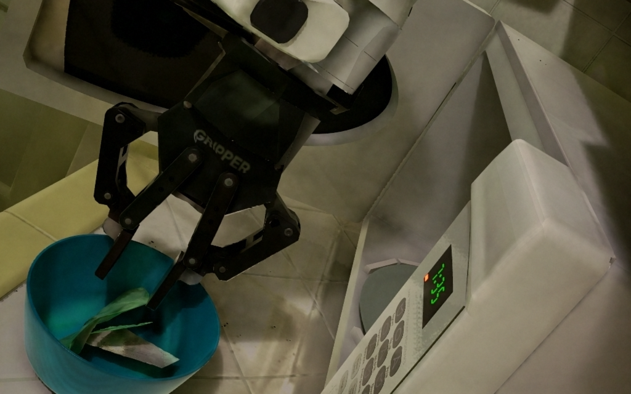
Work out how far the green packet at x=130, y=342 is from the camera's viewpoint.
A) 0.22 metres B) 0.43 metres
B
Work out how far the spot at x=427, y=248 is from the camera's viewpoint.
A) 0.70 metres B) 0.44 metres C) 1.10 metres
A
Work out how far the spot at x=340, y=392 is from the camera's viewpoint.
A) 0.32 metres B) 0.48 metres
A
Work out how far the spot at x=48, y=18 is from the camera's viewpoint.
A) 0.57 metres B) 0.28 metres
A
